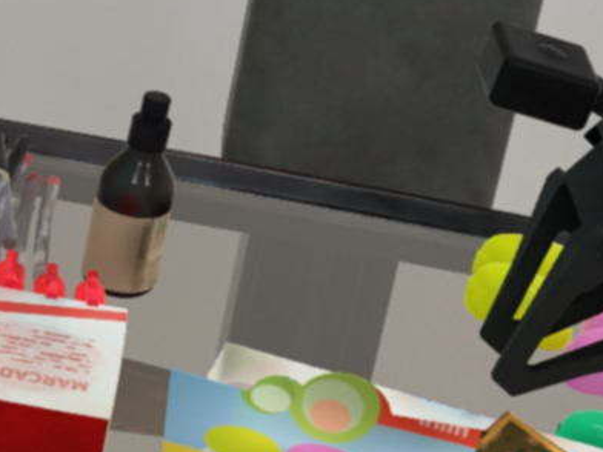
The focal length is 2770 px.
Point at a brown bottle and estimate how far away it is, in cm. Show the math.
Position in the image: (114, 223)
Opposite edges: (113, 296), (143, 153)
Size in the image = sqrt((143 - 113)**2 + (296 - 153)**2) = 146 px
True size ~ 7.1 cm
Depth = focal length * true size / size in the image = 2770 * 7.1 / 146 = 134.7 cm
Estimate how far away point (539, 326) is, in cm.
113.7
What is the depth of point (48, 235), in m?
1.34
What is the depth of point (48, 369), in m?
1.14
